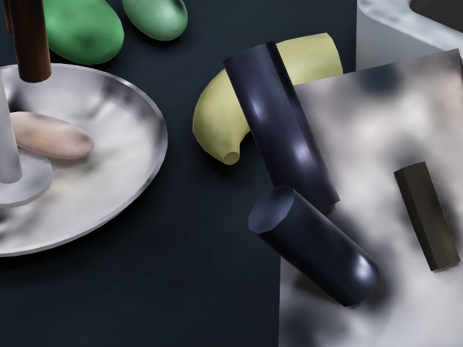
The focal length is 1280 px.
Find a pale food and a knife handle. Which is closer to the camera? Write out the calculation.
Pale food: at (35, 129), depth ≈ 60.5 cm
Knife handle: at (341, 257), depth ≈ 40.5 cm
Compare the depths: 40.5 < 60.5
Closer: knife handle
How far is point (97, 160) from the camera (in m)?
0.610
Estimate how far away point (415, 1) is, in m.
0.628
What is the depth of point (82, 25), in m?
0.655
